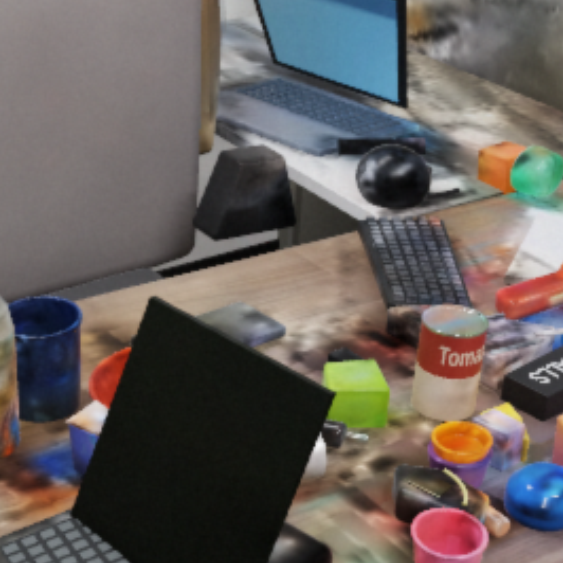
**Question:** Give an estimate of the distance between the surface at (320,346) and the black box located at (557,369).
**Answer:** It comes to 26 centimeters.

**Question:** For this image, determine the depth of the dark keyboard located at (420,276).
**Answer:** The camera is 157 centimeters from the dark keyboard located at (420,276).

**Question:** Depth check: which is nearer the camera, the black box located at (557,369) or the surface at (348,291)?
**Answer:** The black box located at (557,369) is the nearer one.

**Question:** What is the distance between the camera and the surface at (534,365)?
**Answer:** Close to 137 centimeters.

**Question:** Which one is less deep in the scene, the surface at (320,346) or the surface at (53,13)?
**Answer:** Going with the surface at (320,346).

